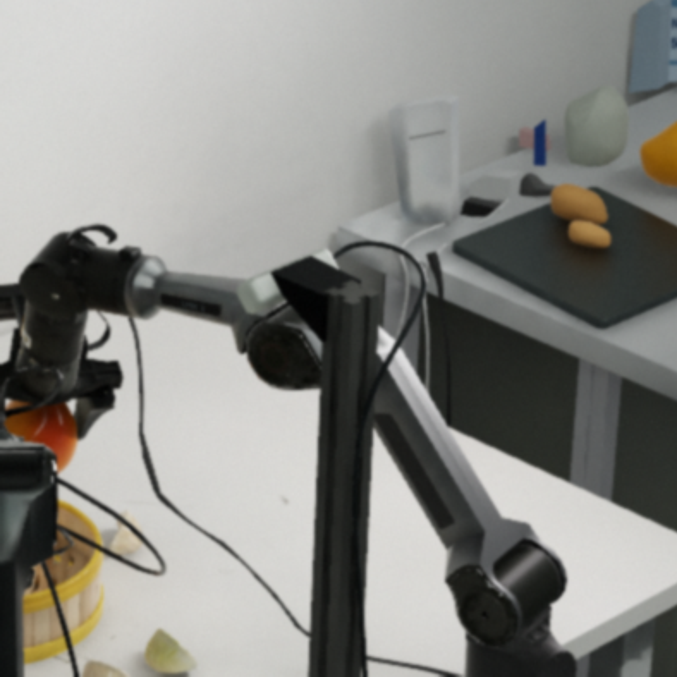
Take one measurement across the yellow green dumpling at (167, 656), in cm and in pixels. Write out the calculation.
Real size ≈ 4.3 cm
Edge pixels: (149, 639), (182, 671)
Apparent size = √((182 - 149)² + (671 - 639)²) = 46 px
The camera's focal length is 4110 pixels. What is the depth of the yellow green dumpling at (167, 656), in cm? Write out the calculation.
Distance = focal length × real size / apparent size = 4110 × 4.3 / 46 = 384.2 cm
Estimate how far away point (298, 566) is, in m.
3.83
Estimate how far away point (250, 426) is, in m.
4.07
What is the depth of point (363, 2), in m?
4.50
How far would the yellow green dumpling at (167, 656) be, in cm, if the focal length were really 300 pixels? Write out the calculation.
Distance = focal length × real size / apparent size = 300 × 4.3 / 46 = 28.0 cm
